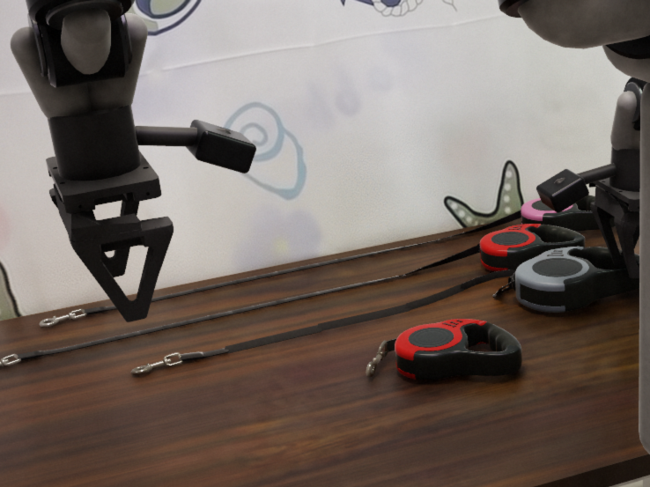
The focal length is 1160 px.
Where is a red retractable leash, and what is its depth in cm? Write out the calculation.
Position in the image: (450, 337)
Opposite edges: (377, 353), (520, 344)
Size in the image = √((520 − 377)² + (353 − 344)²) = 143 px
Real size ≈ 14.8 cm
Depth = focal length × real size ÷ size in the image = 1160 × 14.8 ÷ 143 = 120.1 cm
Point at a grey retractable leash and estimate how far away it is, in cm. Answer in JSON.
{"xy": [585, 280], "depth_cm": 126.5}
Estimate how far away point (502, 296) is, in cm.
132.8
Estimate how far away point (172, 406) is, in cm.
113.3
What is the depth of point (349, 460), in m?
1.02
